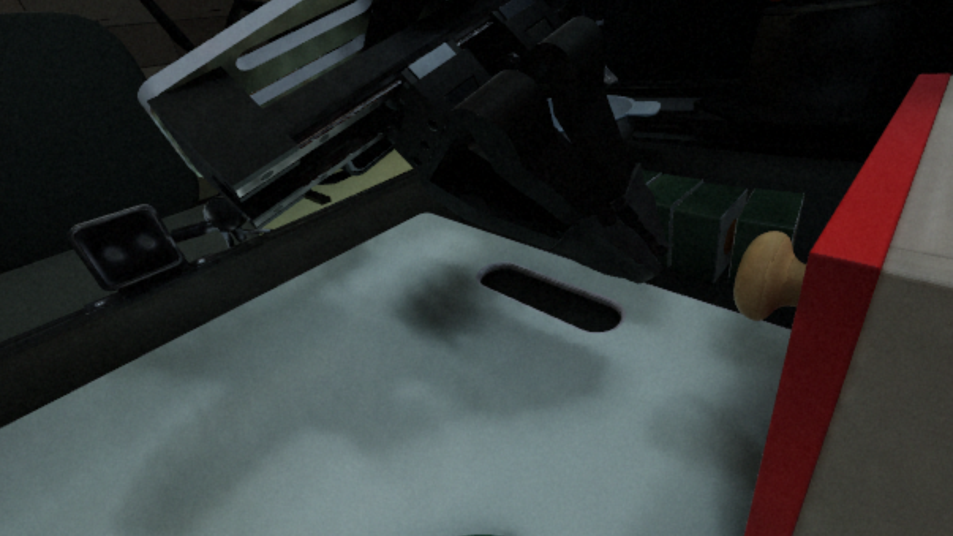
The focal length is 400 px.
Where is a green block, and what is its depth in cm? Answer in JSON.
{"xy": [704, 250], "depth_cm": 18.7}
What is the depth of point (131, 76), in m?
0.932
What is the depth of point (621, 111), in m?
0.351
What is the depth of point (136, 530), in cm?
12.2
